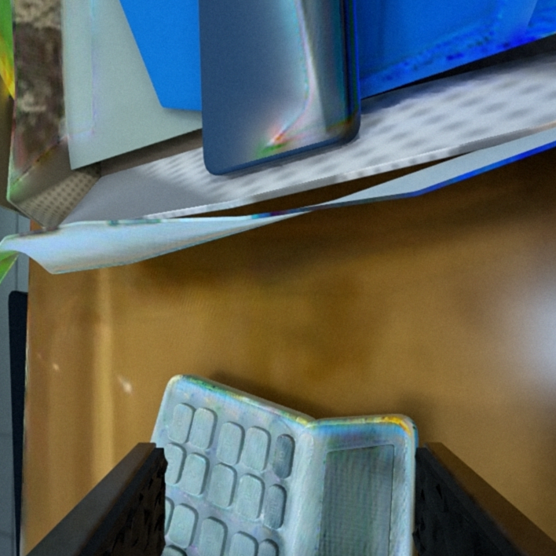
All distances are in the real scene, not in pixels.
Point (150, 459) is how far from point (541, 340)? Tell me briefly. Answer: roughly 13.0 centimetres
depth from camera for point (119, 310)
Tell me briefly. Answer: 30.6 centimetres or so.
Guess how far point (188, 29) is from the lens. Tell me briefly. Answer: Somewhere near 25.2 centimetres.
Find the distance between point (108, 116) and the camera. Tell me briefly. Answer: I'd say 29.2 centimetres.
